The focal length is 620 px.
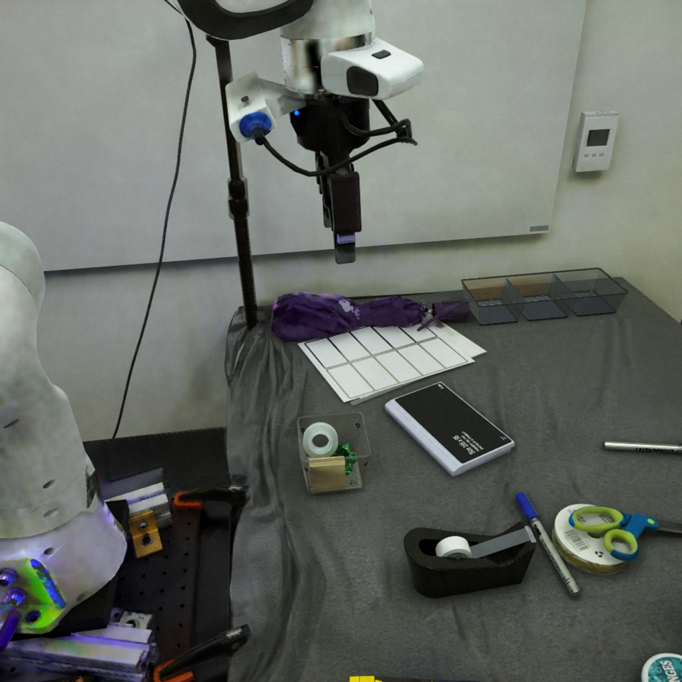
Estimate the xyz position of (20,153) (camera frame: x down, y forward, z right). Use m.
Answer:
(-0.347, 1.154, -0.593)

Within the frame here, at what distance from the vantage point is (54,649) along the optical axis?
65.6 centimetres

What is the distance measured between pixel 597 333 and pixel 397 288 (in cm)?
43.8

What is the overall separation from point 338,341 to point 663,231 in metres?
0.818

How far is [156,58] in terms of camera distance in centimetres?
110.2

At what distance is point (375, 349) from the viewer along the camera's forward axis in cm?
123.5

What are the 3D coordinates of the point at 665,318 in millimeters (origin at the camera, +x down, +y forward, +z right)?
(-47, 1323, 690)

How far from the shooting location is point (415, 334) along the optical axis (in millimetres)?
1279

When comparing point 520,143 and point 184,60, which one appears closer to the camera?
point 184,60

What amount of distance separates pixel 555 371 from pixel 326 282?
1.729 feet

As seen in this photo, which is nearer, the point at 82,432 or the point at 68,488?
the point at 68,488

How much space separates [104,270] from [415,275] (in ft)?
2.229

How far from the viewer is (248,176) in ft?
4.038

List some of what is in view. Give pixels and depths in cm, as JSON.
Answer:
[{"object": "clear box", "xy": [353, 474], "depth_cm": 88.7}, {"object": "silver marker", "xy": [649, 445], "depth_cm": 96.7}, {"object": "clear divided tray", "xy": [551, 295], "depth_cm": 140.0}, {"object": "purple umbrella", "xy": [308, 324], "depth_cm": 125.2}, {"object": "black tape dispenser", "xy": [508, 563], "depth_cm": 74.9}, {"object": "white label sheets", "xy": [419, 357], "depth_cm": 120.7}]

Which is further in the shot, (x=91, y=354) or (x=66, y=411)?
(x=91, y=354)

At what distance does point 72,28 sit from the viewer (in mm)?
1062

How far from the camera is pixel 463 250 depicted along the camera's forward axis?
1.403 meters

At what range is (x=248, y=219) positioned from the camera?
4.185 ft
